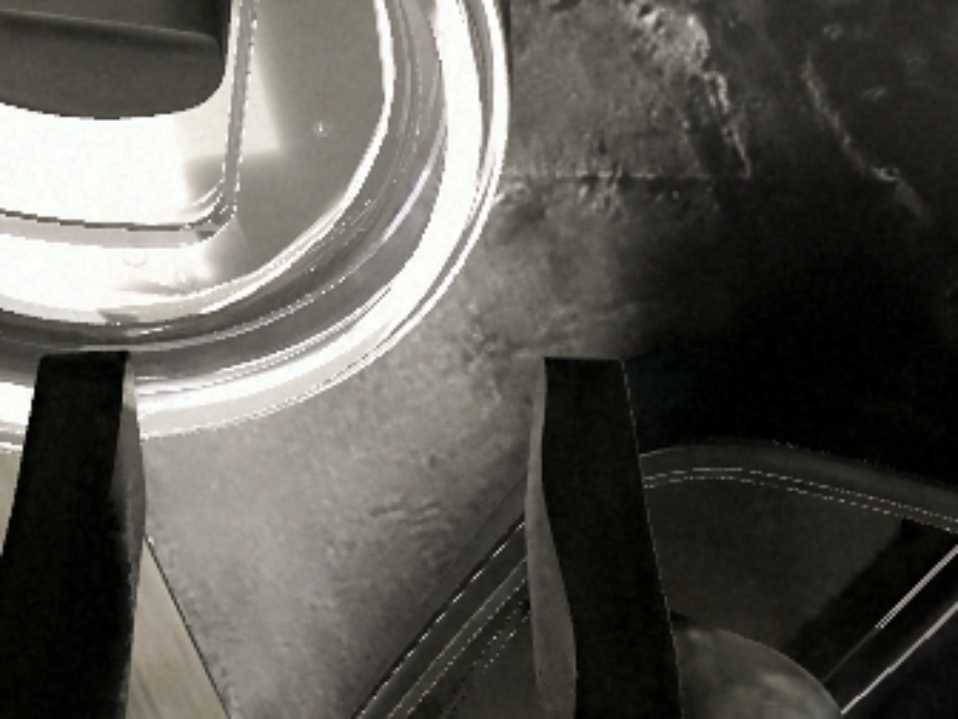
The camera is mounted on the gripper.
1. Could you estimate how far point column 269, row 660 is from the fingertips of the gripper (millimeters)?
257
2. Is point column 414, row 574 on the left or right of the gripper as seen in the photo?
right
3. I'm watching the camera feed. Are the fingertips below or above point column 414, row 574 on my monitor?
above
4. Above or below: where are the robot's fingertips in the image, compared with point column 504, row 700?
above
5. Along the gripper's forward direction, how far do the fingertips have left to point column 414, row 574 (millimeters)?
130
